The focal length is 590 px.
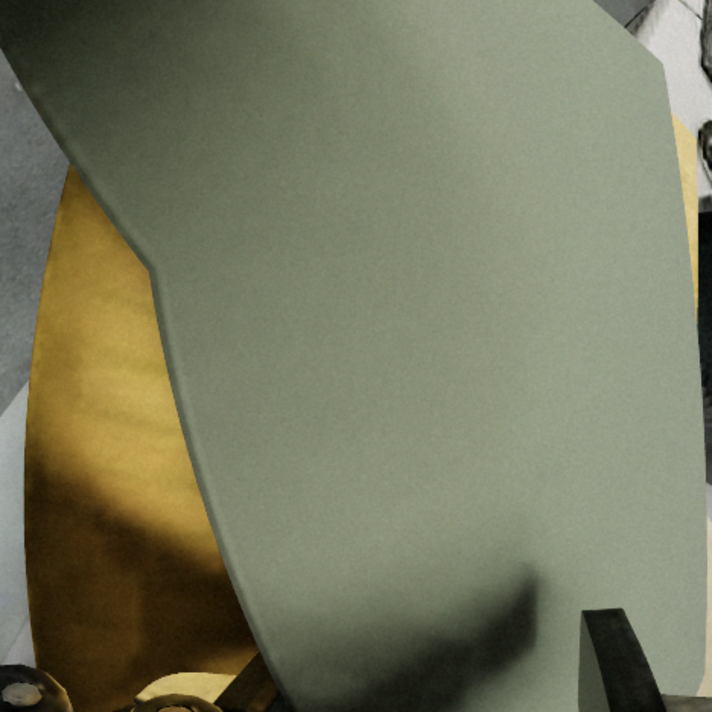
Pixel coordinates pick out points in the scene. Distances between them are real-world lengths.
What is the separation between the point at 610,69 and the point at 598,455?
113mm

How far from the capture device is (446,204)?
90mm

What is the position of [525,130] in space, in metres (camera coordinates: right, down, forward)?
(0.034, -0.046, 0.108)

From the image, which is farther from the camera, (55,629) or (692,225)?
(692,225)

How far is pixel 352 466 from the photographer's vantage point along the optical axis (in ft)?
0.249

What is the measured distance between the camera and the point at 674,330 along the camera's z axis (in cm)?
18.4

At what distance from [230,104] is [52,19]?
23 millimetres

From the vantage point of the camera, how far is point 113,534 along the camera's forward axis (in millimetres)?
96

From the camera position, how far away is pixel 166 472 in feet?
0.331

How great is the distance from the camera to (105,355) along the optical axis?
0.311ft

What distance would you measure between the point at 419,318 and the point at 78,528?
69 millimetres

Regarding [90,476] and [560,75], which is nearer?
[90,476]

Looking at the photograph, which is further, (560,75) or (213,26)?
(560,75)

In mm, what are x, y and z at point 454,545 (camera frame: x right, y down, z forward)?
(14, 31, 91)

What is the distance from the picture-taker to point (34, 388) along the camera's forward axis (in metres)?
0.088

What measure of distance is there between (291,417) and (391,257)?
1.07 inches

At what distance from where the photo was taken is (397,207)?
0.082m
